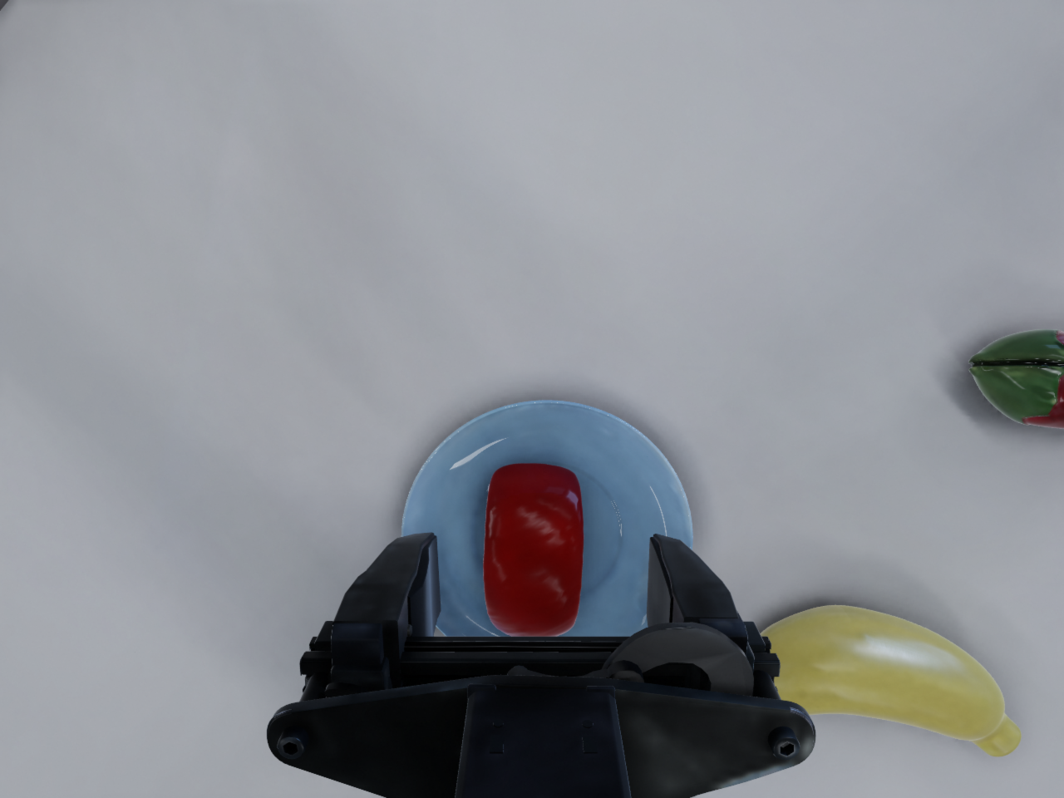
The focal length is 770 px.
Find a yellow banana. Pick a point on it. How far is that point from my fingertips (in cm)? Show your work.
Where the fingertips would meet: pixel (538, 572), depth ≈ 20.7 cm
Yellow banana: pixel (873, 656), depth ≈ 23.5 cm
Forward = object depth - fingertip depth = 23.5 - 20.7 = 2.8 cm
Right of the fingertips ≈ 10.2 cm
Down from the fingertips ≈ 3.2 cm
Total distance = √(forward² + right² + down²) = √(2.8² + 10.2² + 3.2²) = 11.1 cm
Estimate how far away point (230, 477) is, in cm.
25.6
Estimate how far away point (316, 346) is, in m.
0.247
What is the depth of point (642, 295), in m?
0.243
